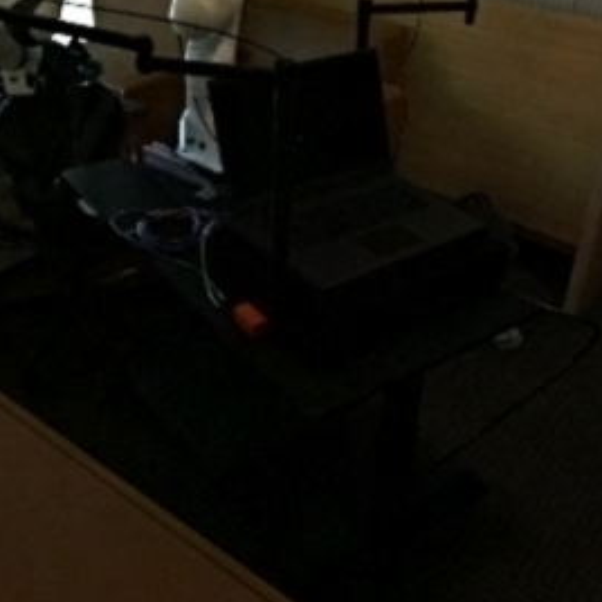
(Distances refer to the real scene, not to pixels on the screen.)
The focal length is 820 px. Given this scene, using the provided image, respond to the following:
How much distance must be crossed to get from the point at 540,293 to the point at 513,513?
0.683 metres

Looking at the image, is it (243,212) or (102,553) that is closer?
(102,553)

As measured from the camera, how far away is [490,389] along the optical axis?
2.389 metres

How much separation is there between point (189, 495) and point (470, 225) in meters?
0.986

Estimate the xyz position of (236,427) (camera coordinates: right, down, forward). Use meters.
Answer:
(-0.151, 0.298, 1.970)

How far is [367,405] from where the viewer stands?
231.5 cm

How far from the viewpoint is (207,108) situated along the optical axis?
1.819 metres

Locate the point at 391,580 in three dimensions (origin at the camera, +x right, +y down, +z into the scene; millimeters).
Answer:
(202, 614, 1850)

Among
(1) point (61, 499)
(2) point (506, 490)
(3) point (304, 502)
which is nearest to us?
(1) point (61, 499)

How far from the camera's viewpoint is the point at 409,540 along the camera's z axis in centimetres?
185.8

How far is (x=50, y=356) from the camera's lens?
2.444m

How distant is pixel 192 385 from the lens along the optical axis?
6.853ft

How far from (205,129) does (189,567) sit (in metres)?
1.111

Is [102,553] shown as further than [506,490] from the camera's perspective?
No

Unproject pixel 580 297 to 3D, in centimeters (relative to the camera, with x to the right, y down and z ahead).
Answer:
(91.1, -1.3, 264.7)

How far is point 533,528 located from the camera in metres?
1.979

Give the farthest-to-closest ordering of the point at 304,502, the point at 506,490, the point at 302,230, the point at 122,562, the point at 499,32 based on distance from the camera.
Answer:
the point at 499,32 → the point at 506,490 → the point at 304,502 → the point at 302,230 → the point at 122,562

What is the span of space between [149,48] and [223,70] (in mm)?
114

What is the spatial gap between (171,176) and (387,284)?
0.726m

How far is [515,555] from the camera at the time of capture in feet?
6.281

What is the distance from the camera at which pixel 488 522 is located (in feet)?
6.534

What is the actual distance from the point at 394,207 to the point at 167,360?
0.863 metres
